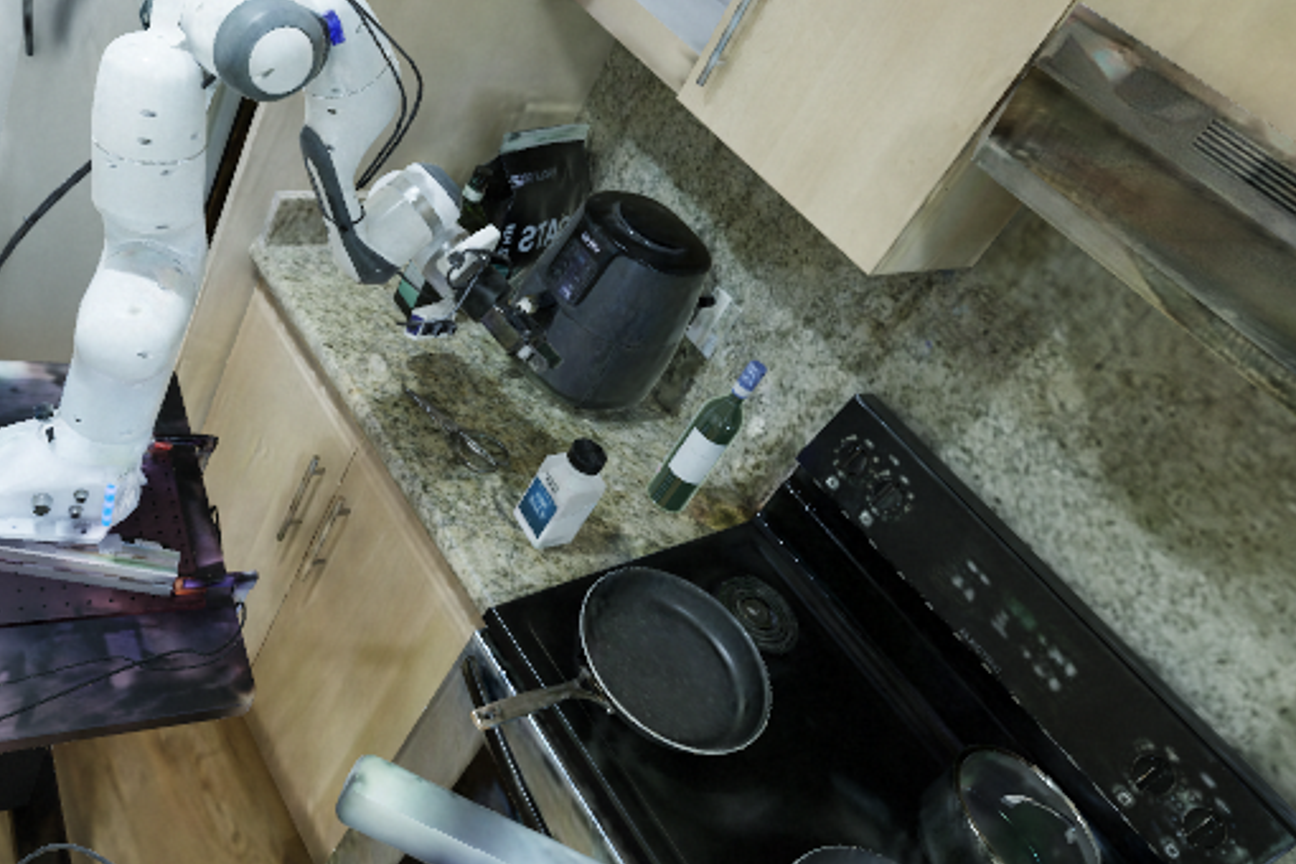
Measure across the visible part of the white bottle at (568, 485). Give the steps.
Real size ≈ 17.8 cm
Endpoints: (531, 541), (597, 442)
Size in pixels = sqrt((597 - 531)^2 + (541 - 442)^2) = 119 px
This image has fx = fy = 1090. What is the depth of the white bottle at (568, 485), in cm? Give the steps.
Depth = focal length * real size / size in pixels = 1090 * 17.8 / 119 = 163.0 cm
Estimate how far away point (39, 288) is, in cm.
219.2
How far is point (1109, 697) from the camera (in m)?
1.417
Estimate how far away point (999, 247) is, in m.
1.568
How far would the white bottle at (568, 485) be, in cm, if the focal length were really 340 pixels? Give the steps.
Depth = focal length * real size / size in pixels = 340 * 17.8 / 119 = 50.9 cm
